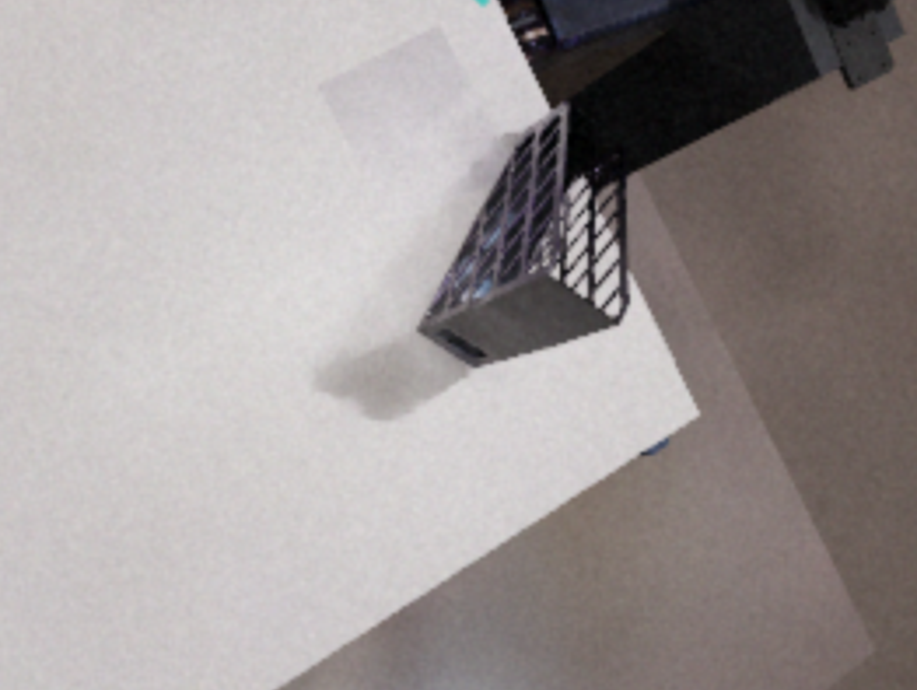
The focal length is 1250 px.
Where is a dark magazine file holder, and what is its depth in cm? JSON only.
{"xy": [498, 299], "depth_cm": 105.8}
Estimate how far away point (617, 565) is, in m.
2.194
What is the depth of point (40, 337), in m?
1.103
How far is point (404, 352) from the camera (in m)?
1.236
